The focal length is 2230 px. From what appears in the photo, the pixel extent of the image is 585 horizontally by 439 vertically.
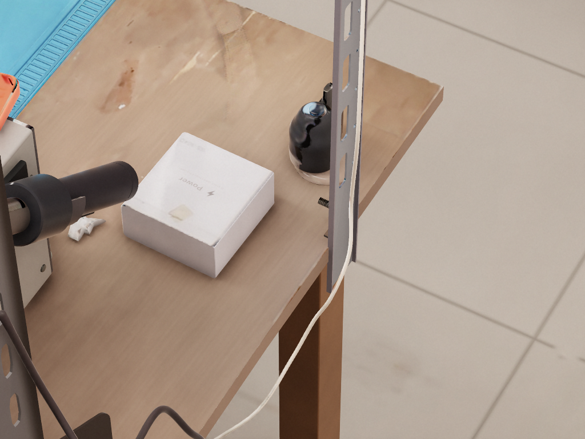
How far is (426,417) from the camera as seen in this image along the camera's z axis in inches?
97.75

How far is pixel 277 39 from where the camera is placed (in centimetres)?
183.2

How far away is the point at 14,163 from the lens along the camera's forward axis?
153.7 cm

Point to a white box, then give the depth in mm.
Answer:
[197,180], 1684 mm

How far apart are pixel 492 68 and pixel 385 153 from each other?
1.09m

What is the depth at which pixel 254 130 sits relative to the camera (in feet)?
5.80

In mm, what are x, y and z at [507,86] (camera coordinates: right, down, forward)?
(269, -167, 2801)

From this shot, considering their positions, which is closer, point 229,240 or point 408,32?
point 229,240

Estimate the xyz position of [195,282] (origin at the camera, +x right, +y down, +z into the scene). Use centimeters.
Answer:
(-7.2, 4.7, 167.2)

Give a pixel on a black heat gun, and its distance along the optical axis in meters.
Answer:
(32, 218), 1.490 meters

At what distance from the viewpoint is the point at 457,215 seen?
2668mm

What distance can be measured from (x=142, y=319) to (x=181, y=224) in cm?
7.5

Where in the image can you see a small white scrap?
[80, 227]

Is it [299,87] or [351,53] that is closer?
[351,53]

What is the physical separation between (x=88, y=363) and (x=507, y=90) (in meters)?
1.27

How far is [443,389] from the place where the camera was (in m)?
2.51

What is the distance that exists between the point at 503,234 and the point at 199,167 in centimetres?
101.1

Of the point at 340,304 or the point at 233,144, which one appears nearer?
the point at 233,144

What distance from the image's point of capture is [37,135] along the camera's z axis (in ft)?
5.79

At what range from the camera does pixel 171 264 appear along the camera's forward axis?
1682mm
